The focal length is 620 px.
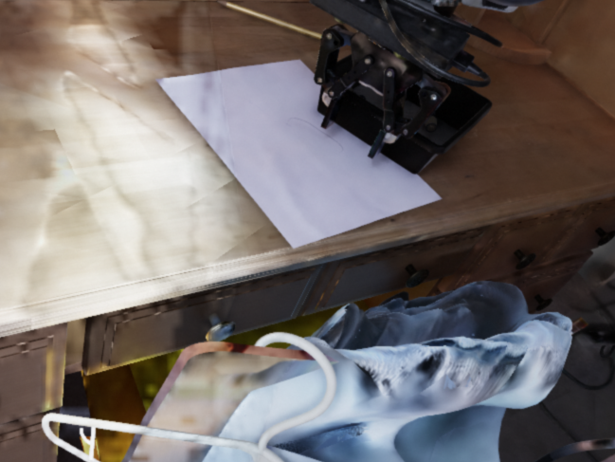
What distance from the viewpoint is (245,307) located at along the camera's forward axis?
62.8 cm

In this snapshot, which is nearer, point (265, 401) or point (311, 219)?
point (265, 401)

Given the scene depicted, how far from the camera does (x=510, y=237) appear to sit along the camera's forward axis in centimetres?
84.0

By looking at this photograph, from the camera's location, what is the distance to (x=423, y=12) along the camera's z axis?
52.1 cm

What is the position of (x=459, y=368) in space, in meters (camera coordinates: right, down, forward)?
(0.108, 0.099, 0.455)

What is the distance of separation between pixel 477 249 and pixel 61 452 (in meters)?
0.846

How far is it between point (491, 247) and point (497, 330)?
25.5 cm

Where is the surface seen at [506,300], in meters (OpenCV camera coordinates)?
(0.188, 0.067, 0.614)

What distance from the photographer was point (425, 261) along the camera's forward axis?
768mm

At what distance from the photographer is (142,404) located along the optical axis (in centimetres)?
78.8

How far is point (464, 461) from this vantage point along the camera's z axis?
0.590 meters

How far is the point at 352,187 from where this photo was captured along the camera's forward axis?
68.6cm

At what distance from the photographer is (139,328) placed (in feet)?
1.825

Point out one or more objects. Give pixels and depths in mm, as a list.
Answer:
- white clothes hanger [259,450]: 477 mm

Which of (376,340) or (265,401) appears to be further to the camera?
(376,340)

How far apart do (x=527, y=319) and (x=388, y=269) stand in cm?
17.9

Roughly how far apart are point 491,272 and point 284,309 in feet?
1.192

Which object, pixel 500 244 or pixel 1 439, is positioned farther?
pixel 500 244
